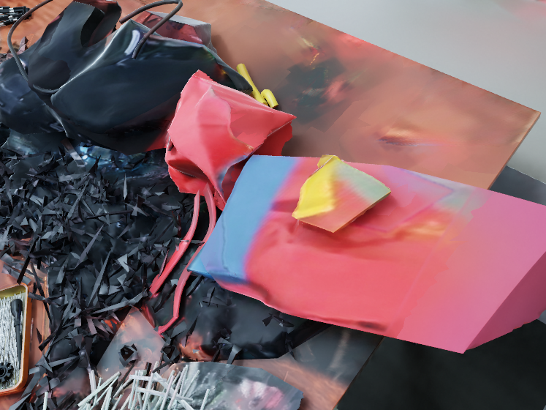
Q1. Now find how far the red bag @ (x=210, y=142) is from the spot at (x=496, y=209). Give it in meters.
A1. My estimate is 0.354 metres.

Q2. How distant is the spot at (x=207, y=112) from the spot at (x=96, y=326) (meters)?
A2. Roughly 0.304 metres.

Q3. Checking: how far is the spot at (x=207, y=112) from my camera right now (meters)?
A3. I'd say 0.708 metres.

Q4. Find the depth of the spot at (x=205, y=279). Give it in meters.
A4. Roughly 0.702 metres from the viewpoint.

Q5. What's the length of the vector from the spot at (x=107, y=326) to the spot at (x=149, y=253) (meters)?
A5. About 0.105 metres apart.

